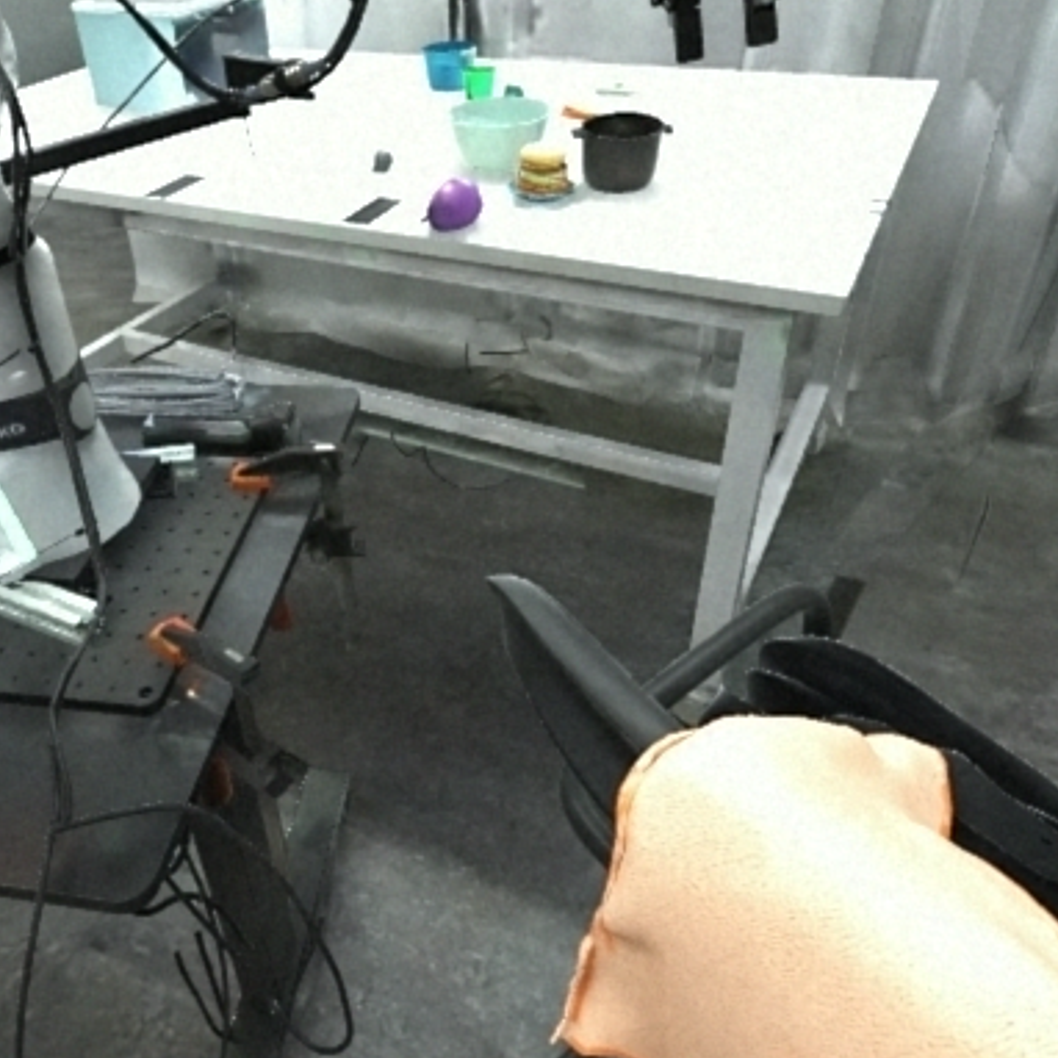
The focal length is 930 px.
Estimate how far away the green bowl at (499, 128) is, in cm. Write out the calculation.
Actual size ≈ 13.8 cm
Edge pixels: (452, 134), (545, 134)
Apparent size = 545 − 452 = 93 px
Depth = focal length × actual size ÷ apparent size = 930 × 13.8 ÷ 93 = 138.0 cm
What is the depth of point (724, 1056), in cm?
33.2
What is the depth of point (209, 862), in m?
0.97
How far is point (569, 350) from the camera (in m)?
2.43
